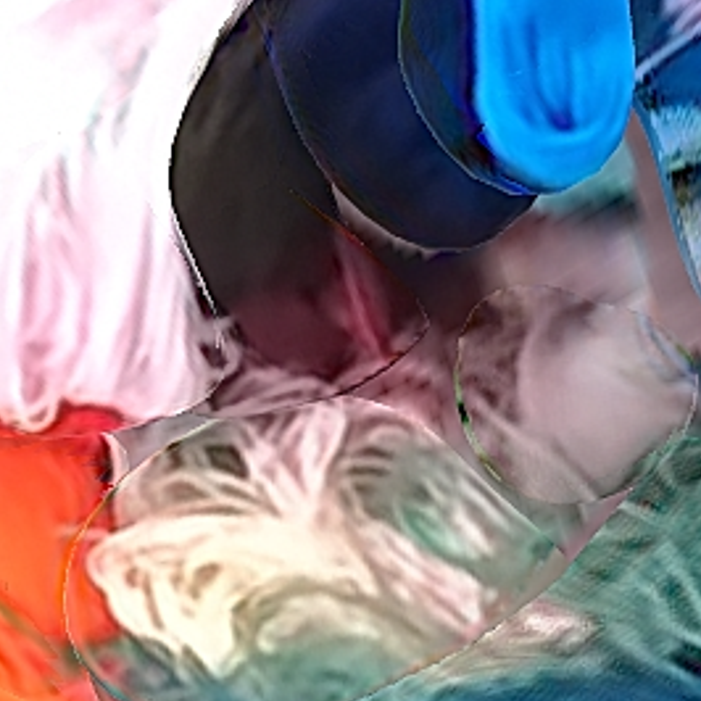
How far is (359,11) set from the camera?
19.4cm

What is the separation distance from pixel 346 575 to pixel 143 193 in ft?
0.375

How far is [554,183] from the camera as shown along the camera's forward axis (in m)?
0.176

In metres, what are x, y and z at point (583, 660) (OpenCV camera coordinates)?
(0.055, 0.075, 0.182)

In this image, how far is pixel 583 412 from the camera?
0.692 ft

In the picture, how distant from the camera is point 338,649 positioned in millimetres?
212

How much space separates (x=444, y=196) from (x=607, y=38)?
5.8 cm

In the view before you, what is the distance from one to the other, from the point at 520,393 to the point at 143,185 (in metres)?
0.113

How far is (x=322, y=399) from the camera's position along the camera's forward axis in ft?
0.796

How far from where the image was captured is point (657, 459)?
0.204 meters

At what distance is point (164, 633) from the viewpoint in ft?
0.722

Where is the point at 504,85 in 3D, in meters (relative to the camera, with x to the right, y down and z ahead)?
(0.033, -0.058, 0.169)

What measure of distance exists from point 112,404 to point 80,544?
0.052m

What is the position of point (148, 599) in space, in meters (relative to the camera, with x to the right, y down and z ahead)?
(-0.059, 0.071, 0.223)

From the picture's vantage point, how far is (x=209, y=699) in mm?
214

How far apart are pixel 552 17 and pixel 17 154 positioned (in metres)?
0.126

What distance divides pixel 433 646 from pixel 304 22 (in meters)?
0.168

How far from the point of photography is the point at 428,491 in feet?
0.746
